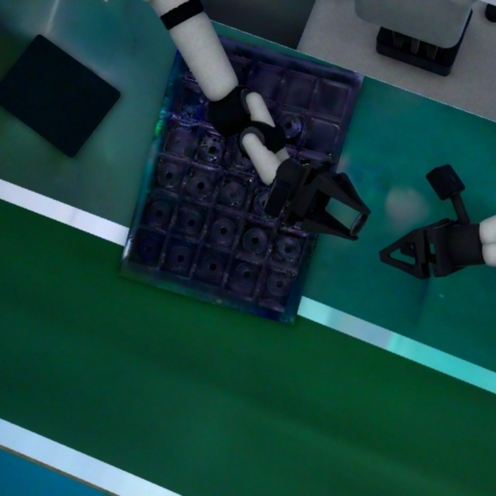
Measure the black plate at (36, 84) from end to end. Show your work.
Real size ≈ 17.8 cm
Edge pixels: (14, 64), (97, 126)
Apparent size = √((97 − 14)² + (126 − 64)²) = 104 px
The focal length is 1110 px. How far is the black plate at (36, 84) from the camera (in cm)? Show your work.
Depth = focal length × real size ÷ apparent size = 1110 × 17.8 ÷ 104 = 190.0 cm
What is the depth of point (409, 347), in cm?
173.9
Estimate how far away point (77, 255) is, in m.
1.81
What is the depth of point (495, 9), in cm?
221.6
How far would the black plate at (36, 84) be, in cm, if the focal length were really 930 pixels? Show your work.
Depth = focal length × real size ÷ apparent size = 930 × 17.8 ÷ 104 = 159.2 cm
